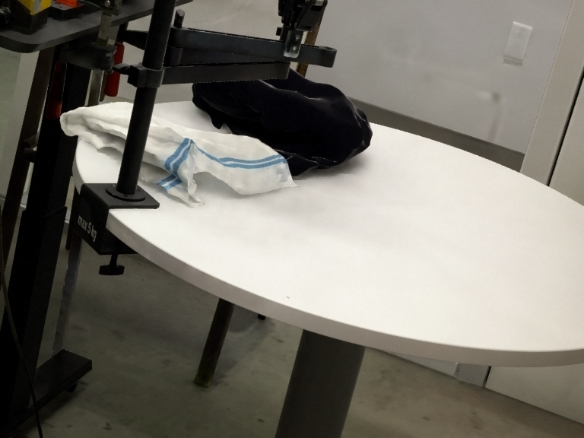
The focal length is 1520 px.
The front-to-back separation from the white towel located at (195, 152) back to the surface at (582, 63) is 1.07 m.
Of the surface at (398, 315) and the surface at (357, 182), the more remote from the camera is the surface at (357, 182).
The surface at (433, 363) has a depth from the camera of 3.52 m.
